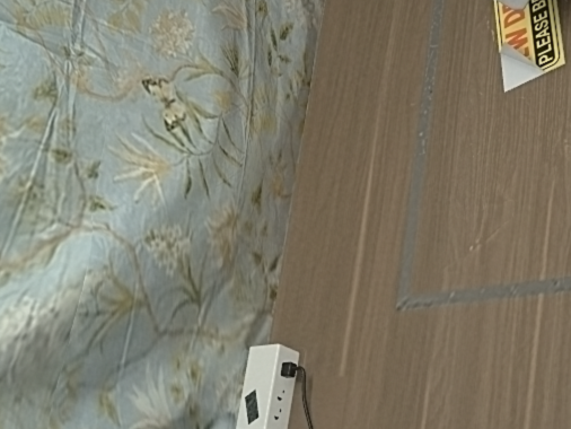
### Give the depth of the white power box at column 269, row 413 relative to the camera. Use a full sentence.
The estimated depth of the white power box at column 269, row 413 from the camera is 208 cm.

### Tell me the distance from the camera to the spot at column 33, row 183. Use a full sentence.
Along the camera's viewing axis, the spot at column 33, row 183 is 186 cm out.

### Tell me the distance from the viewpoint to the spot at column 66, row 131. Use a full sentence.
Relative to the camera, the spot at column 66, row 131 sits at a depth of 192 cm.

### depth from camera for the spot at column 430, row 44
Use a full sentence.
From the lens, the spot at column 430, row 44 is about 219 cm away.

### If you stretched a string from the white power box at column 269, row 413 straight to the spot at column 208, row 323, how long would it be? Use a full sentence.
A straight line from the white power box at column 269, row 413 to the spot at column 208, row 323 would be 17 cm long.

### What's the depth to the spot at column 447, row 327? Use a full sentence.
The spot at column 447, row 327 lies at roughly 195 cm from the camera.

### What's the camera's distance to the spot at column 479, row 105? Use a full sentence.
From the lens, the spot at column 479, row 105 is about 207 cm away.

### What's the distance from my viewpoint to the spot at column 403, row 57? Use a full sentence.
The camera is separated from the spot at column 403, row 57 by 223 cm.

